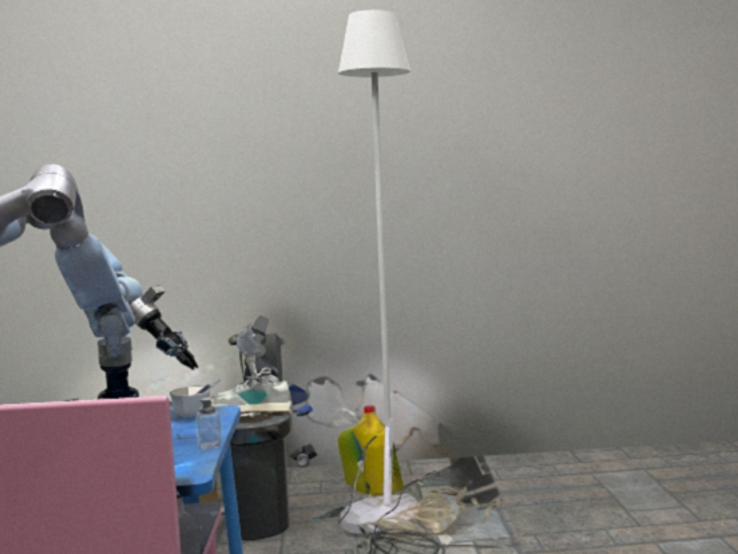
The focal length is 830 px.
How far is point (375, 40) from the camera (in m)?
2.43
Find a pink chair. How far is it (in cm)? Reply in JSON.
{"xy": [83, 475], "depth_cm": 134.4}
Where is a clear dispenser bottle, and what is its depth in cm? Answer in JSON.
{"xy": [206, 427], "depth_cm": 199.9}
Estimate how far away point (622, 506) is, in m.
2.77
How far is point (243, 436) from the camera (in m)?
2.50
